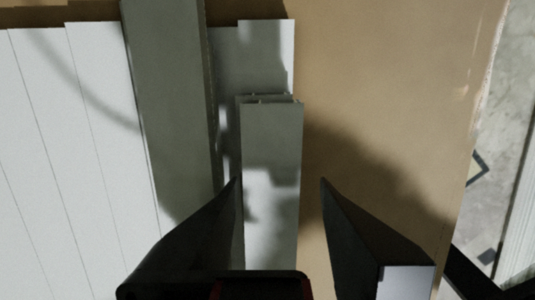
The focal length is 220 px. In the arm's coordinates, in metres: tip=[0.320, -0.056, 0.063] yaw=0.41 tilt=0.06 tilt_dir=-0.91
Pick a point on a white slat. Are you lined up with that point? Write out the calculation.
White slat: at (36, 62)
Where the gripper would land: (278, 188)
Gap right in the picture ≈ -0.186 m
Gap up in the picture ≈ 0.089 m
Picture right, in the arm's axes = (cos(yaw), sin(yaw)) = (cos(0.41), sin(0.41)) = (0.917, 0.399)
Picture up, in the arm's axes = (-sin(yaw), cos(yaw)) = (-0.399, 0.917)
Move = gap right × picture right + gap up × picture up = -0.186 × (0.917, 0.399) + 0.089 × (-0.399, 0.917) = (-0.206, 0.007) m
Target = tip + move = (0.320, -0.056) + (-0.206, 0.007) = (0.114, -0.049) m
Distance to move = √((-0.206)² + 0.007²) = 0.206 m
Lined up (within 0.02 m)? 0.206 ≥ 0.02, so no
